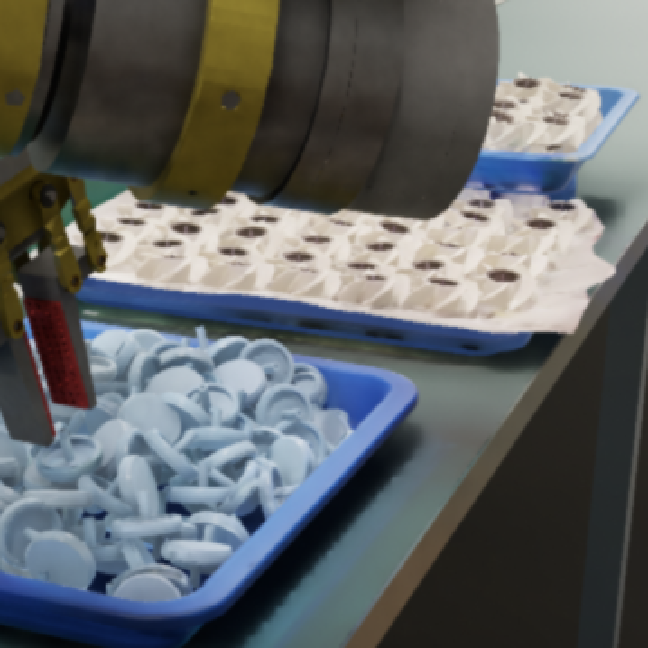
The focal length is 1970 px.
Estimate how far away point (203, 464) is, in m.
0.929
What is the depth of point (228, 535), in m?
0.911
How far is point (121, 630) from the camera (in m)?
0.833
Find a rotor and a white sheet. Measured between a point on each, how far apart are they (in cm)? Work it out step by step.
Rotor: pixel (367, 291), depth ≈ 121.7 cm
White sheet: pixel (551, 314), depth ≈ 121.4 cm
Offset across the image ≈ 11.4 cm
Depth offset = 121.7 - 121.4 = 0.3 cm
Straight-line distance = sqrt(offset across the image^2 + depth offset^2) = sqrt(11.4^2 + 0.3^2) = 11.4 cm
